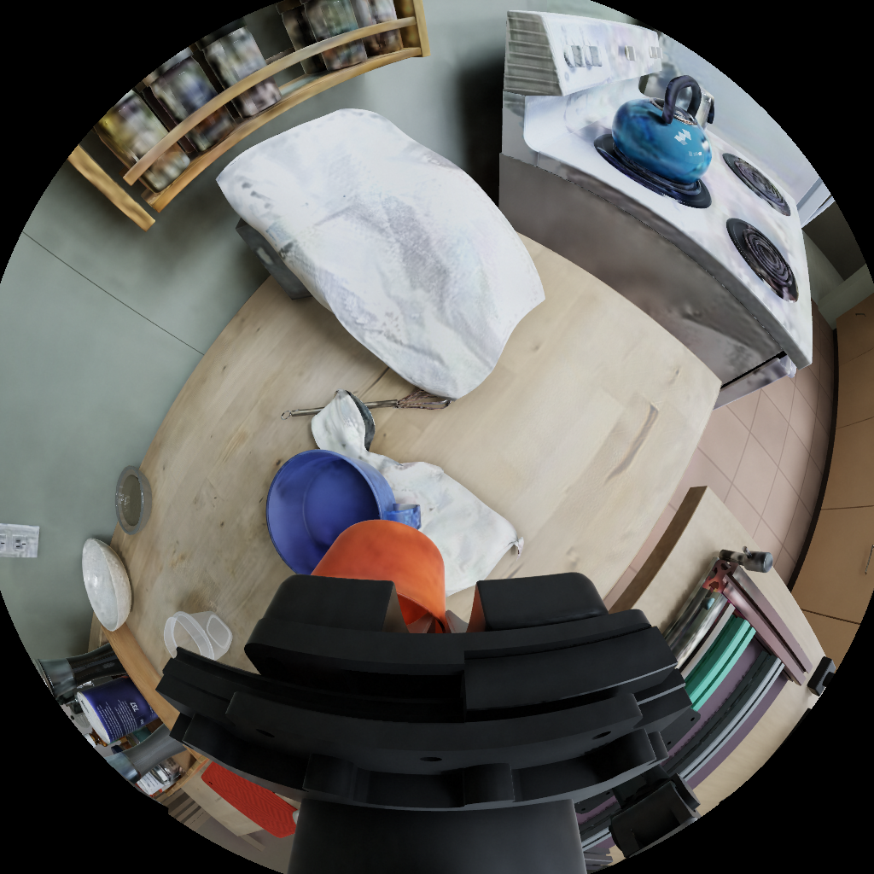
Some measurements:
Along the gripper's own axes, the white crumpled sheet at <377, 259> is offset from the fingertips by 5 cm to the left, 19 cm up and 15 cm forward.
